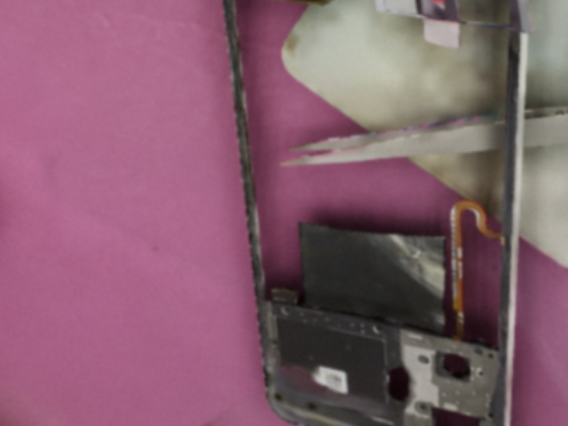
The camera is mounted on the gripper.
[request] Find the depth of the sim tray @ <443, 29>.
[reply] ~24.5 centimeters.
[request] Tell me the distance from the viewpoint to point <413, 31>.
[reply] ~25.6 centimeters.
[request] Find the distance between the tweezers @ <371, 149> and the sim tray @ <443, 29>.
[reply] ~3.9 centimeters.
